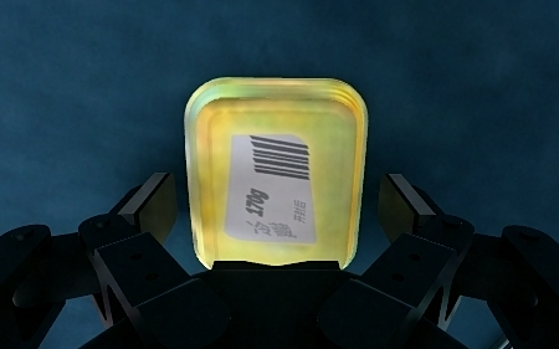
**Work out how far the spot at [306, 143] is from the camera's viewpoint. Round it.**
13 centimetres.

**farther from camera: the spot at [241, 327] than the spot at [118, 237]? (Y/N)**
N.

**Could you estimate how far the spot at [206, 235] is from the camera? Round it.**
15 centimetres.

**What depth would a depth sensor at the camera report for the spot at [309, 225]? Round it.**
14 centimetres.

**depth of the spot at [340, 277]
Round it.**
8 centimetres.

